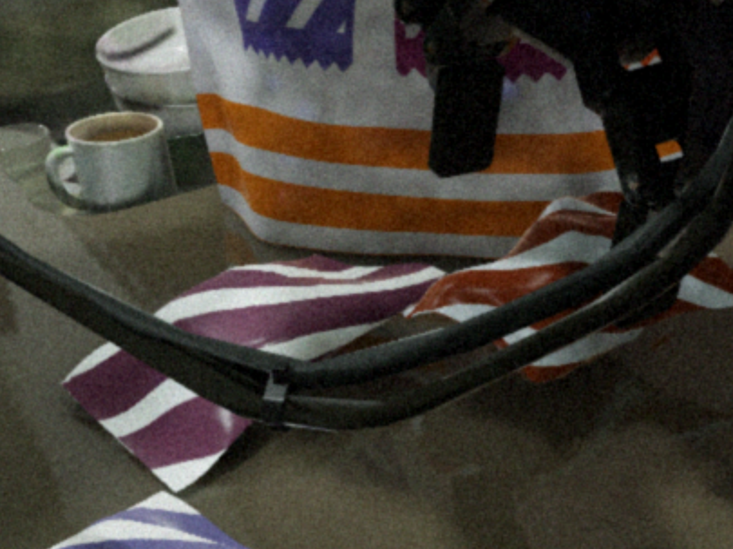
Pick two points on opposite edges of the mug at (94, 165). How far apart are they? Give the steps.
Real span ≈ 10.8 cm
Edges: (47, 176), (168, 150)
Span in pixels = √((168 - 47)² + (176 - 150)²) = 124 px
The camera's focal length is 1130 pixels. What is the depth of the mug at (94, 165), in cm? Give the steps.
Depth = focal length × real span / span in pixels = 1130 × 10.8 / 124 = 98.4 cm
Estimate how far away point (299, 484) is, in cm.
32.4
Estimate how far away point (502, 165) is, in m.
0.425
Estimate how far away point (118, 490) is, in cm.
32.8
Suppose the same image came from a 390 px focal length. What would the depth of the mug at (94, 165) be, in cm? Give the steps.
Depth = focal length × real span / span in pixels = 390 × 10.8 / 124 = 34.0 cm
